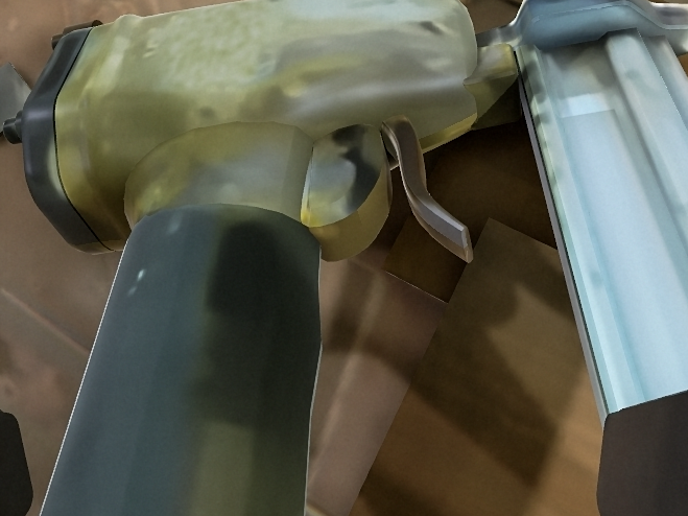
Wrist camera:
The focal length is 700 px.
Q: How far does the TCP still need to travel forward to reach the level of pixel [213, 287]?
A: 62 mm from the fingertips.
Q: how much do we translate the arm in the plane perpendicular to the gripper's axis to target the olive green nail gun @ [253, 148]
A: Adjust 26 mm to the left and 4 mm up.
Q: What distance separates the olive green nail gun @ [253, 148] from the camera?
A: 166 mm from the camera.
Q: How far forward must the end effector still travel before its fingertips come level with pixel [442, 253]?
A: That'd be 123 mm.
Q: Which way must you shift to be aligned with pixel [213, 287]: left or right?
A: Should be left.
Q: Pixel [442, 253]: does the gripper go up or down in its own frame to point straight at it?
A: In the gripper frame, the vertical direction toward pixel [442, 253] is down.
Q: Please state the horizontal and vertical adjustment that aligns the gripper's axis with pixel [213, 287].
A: In gripper coordinates, pointing the fingers straight at pixel [213, 287] calls for a shift of 27 mm to the left and 14 mm down.
